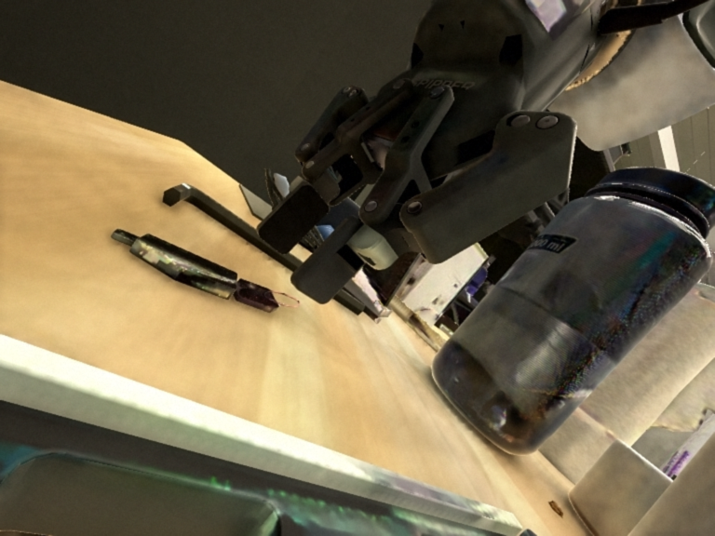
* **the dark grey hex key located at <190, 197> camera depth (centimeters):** 18.9
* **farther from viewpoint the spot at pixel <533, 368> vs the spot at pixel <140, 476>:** spot at pixel <533, 368>
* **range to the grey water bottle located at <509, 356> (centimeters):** 18.5
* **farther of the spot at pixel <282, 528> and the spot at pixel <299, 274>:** spot at pixel <299, 274>
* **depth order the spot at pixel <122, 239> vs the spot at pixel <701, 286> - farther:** spot at pixel <701, 286>
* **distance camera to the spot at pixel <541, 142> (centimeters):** 8.6
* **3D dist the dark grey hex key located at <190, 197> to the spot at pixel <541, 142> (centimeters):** 19.7
